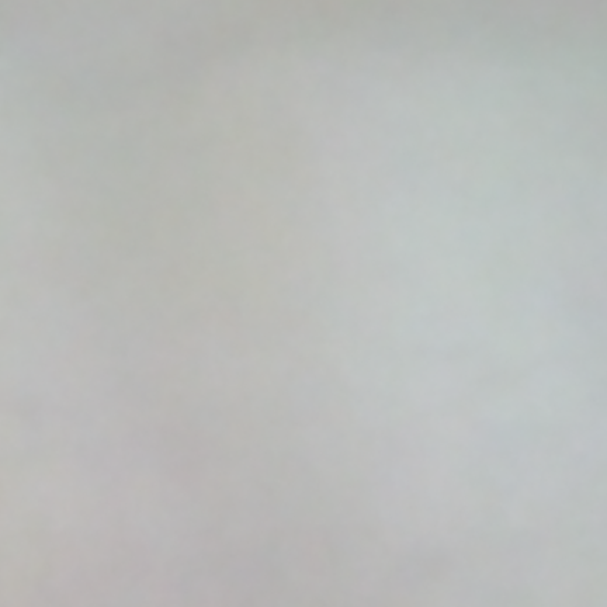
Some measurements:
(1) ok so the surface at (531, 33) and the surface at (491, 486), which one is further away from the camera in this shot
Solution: The surface at (531, 33)
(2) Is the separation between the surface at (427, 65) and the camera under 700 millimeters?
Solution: Yes
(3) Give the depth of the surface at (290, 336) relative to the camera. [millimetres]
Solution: Roughly 457 millimeters
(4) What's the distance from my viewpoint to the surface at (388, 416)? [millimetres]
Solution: Roughly 446 millimeters
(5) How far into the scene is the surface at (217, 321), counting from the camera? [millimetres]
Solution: Roughly 459 millimeters
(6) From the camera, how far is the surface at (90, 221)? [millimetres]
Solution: Roughly 473 millimeters
